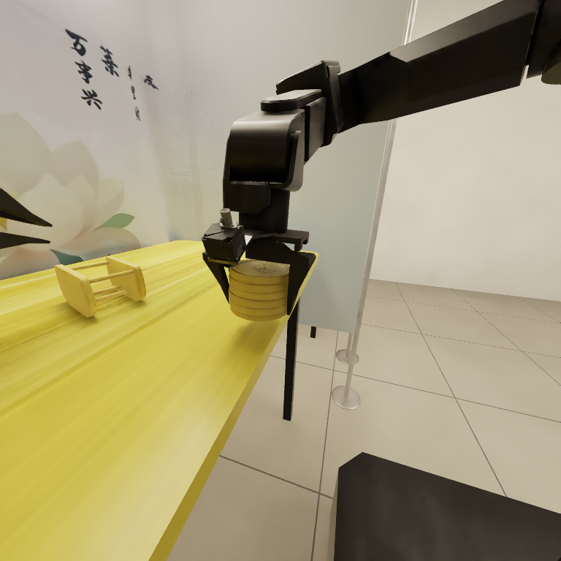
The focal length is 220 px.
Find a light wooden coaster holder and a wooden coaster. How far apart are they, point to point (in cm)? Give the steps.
Light wooden coaster holder: pixel (71, 286), depth ≈ 32.4 cm
Wooden coaster: pixel (240, 307), depth ≈ 25.9 cm
Offset across the image ≈ 25.7 cm
Depth offset = 32.4 - 25.9 = 6.5 cm
Straight-line distance = √(offset across the image² + depth offset²) = √(25.7² + 6.5²) = 26.5 cm
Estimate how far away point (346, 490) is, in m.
0.55
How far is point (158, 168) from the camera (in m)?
0.80
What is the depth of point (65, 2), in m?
0.50
